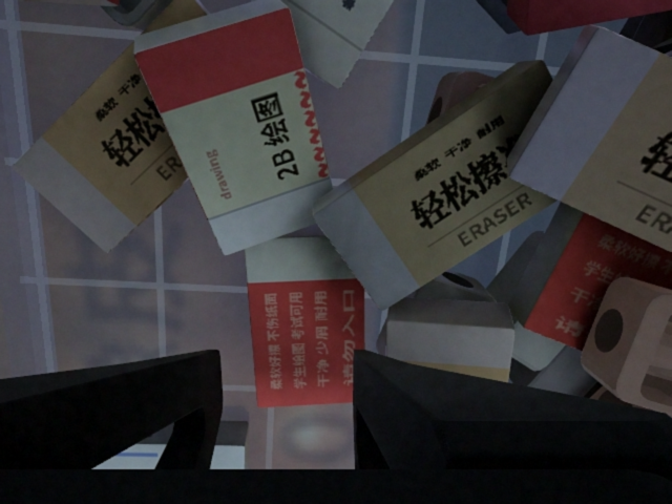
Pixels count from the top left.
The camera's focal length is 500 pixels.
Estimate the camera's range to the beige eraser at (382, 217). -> 9.9 cm.
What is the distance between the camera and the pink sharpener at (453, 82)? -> 10.2 cm.
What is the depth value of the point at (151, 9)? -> 9.5 cm.
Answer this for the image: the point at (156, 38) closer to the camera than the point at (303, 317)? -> Yes.
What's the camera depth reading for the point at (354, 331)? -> 11.9 cm.
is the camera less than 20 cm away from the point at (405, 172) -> Yes.
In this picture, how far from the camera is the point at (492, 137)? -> 9.5 cm.
